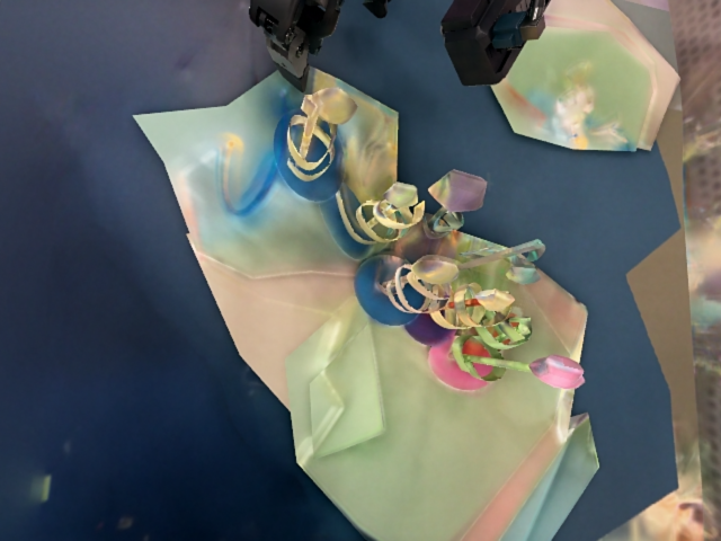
sensor-to-spot at (493,497) distance ... 242 millimeters
sensor-to-spot at (11,183) distance ... 227 millimeters
camera depth of the spot at (706,512) ... 269 millimeters
the spot at (69,135) distance from lens ... 235 millimeters
the spot at (437,103) camera depth ... 278 millimeters
the spot at (107,478) depth ... 216 millimeters
the spot at (6,240) z-depth ... 223 millimeters
point-to-point distance the spot at (69,135)–the spot at (11,183) ... 45 millimeters
